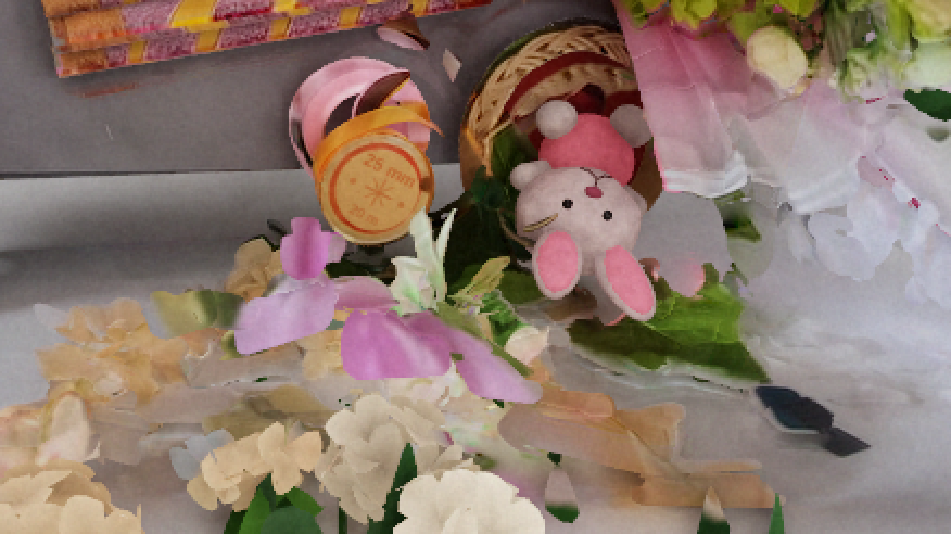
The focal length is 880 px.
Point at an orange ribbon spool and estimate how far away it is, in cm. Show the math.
Position in the image: (359, 202)
Endpoints: (361, 245), (385, 106)
Apparent size = √((385 - 361)² + (245 - 106)²) = 141 px
True size ≈ 7.5 cm
Distance from the camera = focal length × true size / apparent size = 880 × 7.5 / 141 = 46.8 cm
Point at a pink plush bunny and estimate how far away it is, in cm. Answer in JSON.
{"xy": [576, 161], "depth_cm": 50.0}
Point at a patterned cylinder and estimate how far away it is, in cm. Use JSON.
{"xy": [83, 35], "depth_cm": 43.1}
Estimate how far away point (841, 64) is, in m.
0.398
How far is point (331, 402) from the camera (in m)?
0.404
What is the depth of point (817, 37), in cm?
40.9
